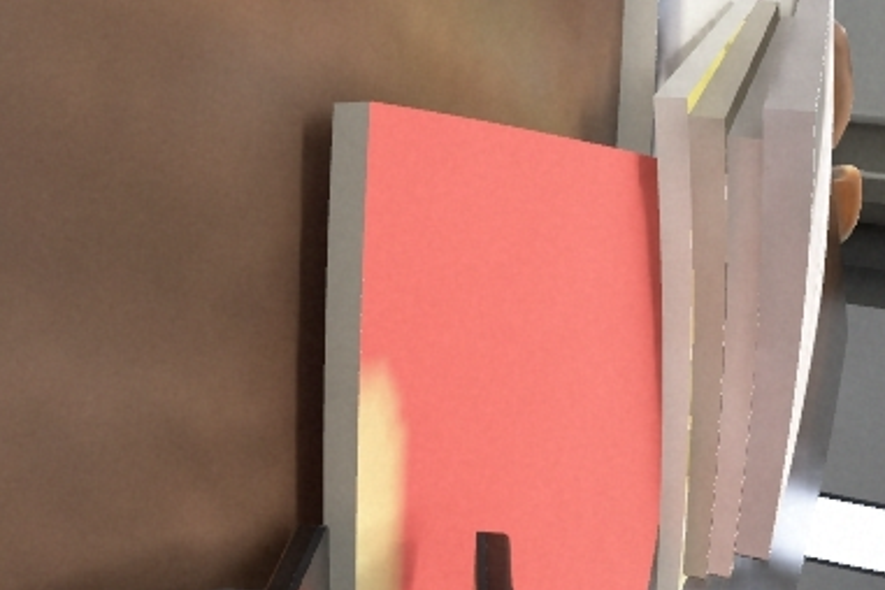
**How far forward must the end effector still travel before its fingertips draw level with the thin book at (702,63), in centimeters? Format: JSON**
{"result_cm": 13.0}

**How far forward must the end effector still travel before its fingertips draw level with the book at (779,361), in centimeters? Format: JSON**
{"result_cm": 11.5}

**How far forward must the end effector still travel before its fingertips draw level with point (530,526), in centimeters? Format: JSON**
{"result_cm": 6.1}

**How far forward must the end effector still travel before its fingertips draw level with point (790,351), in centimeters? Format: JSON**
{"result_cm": 11.1}

